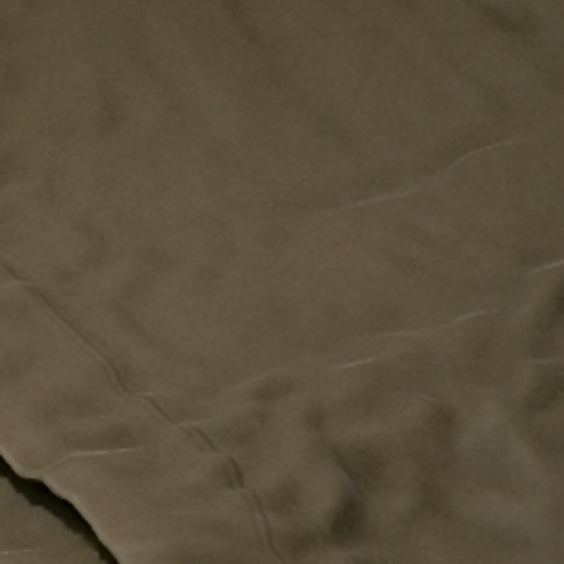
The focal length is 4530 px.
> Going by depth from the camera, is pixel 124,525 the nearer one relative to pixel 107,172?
Yep
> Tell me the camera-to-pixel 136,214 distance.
~110.6 centimeters
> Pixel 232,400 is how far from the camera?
~103.3 centimeters
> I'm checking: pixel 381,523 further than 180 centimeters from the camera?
Nope
